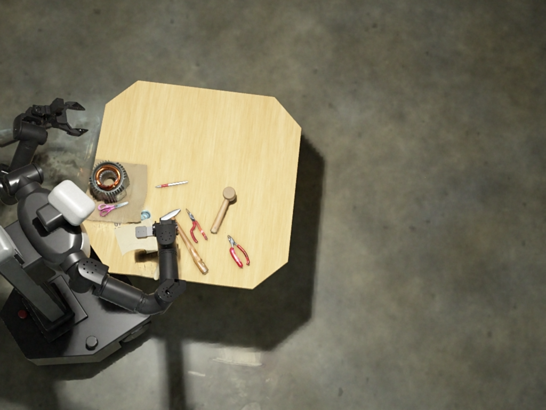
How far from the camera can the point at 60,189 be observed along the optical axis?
3.05 meters

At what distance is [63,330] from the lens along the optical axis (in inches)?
159.90

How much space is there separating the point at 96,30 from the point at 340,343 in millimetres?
2222

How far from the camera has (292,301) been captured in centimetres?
451.1

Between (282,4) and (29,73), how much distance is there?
4.911ft

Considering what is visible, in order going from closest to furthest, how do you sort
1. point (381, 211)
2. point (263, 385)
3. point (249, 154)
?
1. point (249, 154)
2. point (263, 385)
3. point (381, 211)

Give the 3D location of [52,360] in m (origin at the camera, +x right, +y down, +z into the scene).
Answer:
(-1.069, 0.753, 4.163)

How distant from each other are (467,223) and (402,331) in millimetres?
710

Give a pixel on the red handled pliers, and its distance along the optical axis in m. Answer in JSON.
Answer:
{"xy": [232, 251], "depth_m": 3.742}

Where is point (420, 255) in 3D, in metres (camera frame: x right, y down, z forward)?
(0.798, 0.272, 4.632)

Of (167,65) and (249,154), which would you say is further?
(167,65)

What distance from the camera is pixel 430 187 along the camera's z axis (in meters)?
4.75

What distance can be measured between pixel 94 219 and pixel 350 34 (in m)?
2.03

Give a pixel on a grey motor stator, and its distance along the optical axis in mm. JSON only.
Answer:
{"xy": [108, 169], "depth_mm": 3733}

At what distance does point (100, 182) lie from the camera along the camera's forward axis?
3.70 metres

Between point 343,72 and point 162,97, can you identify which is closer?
point 162,97

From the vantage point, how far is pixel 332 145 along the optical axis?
4.78m

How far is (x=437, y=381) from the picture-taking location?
14.562 feet

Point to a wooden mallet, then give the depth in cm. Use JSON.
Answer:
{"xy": [226, 195], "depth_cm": 375.9}

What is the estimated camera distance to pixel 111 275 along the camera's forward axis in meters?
4.19
